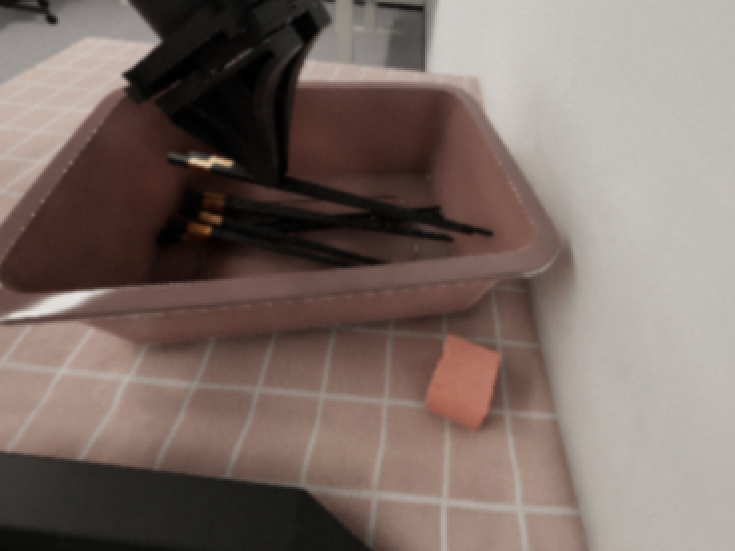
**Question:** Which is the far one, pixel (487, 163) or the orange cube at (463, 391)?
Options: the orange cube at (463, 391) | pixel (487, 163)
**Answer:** pixel (487, 163)

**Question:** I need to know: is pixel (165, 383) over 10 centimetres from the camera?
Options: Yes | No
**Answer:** Yes

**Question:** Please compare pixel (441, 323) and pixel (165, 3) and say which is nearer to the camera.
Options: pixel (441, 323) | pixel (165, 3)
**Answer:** pixel (165, 3)

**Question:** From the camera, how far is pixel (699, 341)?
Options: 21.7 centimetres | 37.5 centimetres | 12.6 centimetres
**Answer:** 12.6 centimetres

